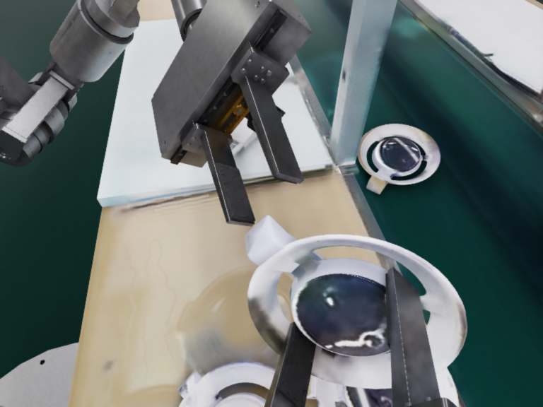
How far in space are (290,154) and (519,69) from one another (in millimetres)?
824

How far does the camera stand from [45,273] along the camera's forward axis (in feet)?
4.22

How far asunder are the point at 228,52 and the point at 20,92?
0.38 m

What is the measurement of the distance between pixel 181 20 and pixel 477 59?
0.79 meters

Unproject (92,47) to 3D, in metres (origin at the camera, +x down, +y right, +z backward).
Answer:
(-0.199, -0.228, -0.424)

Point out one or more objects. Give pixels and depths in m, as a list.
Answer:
- round disc (405, 151): 0.571 m
- round fixture (336, 292): 0.207 m

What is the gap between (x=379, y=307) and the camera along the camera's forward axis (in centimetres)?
20.3

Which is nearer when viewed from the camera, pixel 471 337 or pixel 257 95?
pixel 257 95

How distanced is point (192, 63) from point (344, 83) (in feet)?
0.83

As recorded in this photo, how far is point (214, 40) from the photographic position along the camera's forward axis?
0.27 m

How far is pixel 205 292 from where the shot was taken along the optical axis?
429mm

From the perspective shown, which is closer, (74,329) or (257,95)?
(257,95)

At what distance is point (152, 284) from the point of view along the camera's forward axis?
43.5 centimetres

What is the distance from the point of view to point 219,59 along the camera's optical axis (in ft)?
0.84

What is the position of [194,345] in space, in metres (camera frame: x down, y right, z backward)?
(0.166, -0.090, -0.386)

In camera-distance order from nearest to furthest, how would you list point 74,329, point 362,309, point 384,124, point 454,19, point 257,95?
1. point 362,309
2. point 257,95
3. point 384,124
4. point 454,19
5. point 74,329

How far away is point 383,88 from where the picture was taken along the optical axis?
75.2 centimetres

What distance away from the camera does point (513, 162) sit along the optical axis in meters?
0.60
